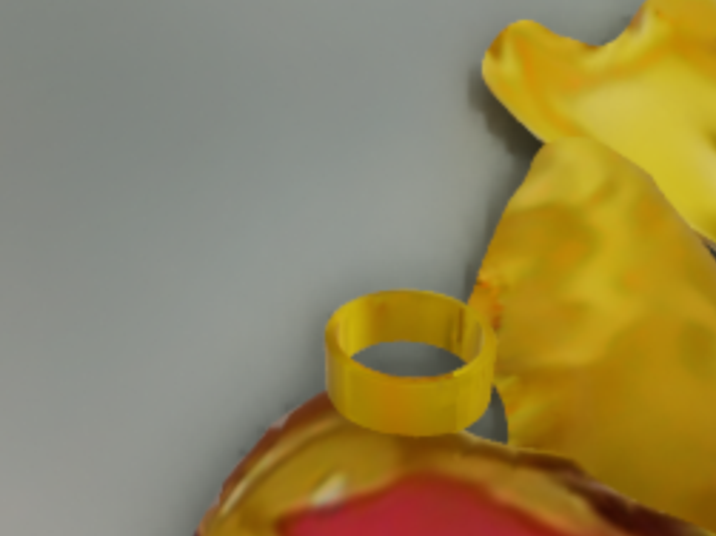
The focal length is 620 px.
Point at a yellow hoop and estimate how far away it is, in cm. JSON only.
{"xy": [406, 414], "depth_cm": 8.1}
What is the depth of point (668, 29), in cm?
10.9
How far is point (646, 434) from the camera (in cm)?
9.1
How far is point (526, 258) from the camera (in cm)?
10.0
